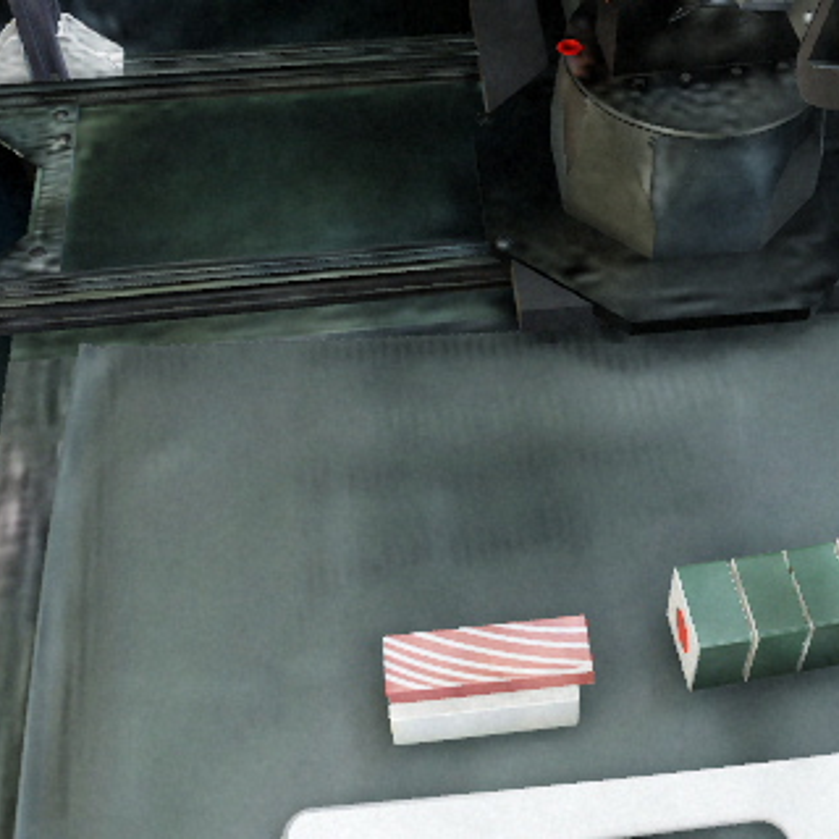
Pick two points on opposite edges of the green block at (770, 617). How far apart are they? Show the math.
Real size ≈ 4.9 cm
Edges: (763, 553), (778, 675)
Size in the image = √((778 - 763)² + (675 - 553)²) = 123 px
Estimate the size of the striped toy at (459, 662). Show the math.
Real size ≈ 7.6 cm
Edges: (385, 671), (589, 649)
Size in the image = √((589 - 385)² + (671 - 649)²) = 205 px
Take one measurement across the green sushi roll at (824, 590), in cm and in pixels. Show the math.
Real size ≈ 4.9 cm
Edges: (819, 543), (833, 665)
Size in the image = √((833 - 819)² + (665 - 543)²) = 123 px
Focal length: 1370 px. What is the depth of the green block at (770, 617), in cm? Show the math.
Depth = focal length × real size / size in the image = 1370 × 4.9 / 123 = 54.6 cm
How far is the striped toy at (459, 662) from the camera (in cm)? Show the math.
Depth = focal length × real size / size in the image = 1370 × 7.6 / 205 = 50.8 cm
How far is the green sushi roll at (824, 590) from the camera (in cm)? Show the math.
Depth = focal length × real size / size in the image = 1370 × 4.9 / 123 = 54.6 cm
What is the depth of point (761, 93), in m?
0.616
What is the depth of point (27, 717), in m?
0.525
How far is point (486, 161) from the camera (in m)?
0.693
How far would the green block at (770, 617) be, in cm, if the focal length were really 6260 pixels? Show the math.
Depth = focal length × real size / size in the image = 6260 × 4.9 / 123 = 249.4 cm
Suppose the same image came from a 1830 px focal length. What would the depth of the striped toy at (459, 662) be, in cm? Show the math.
Depth = focal length × real size / size in the image = 1830 × 7.6 / 205 = 67.8 cm
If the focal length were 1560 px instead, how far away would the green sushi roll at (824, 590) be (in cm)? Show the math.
Depth = focal length × real size / size in the image = 1560 × 4.9 / 123 = 62.1 cm
